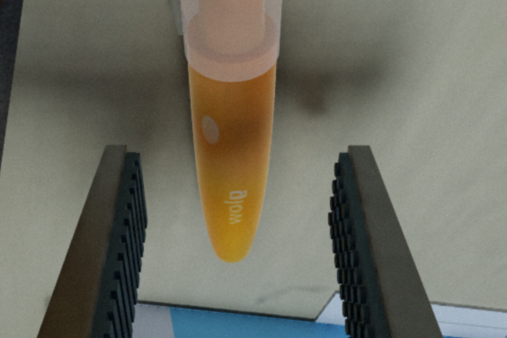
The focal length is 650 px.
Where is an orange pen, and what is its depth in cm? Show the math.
Pixel: (222, 167)
Edges: (196, 162), (268, 162)
Size in the image = 268 - 196 = 72 px
Actual size ≈ 1.9 cm
Distance from the camera = focal length · actual size / size in the image = 650 · 1.9 / 72 = 17.2 cm
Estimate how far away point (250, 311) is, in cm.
27.2
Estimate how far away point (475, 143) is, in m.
0.190
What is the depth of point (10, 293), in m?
0.261
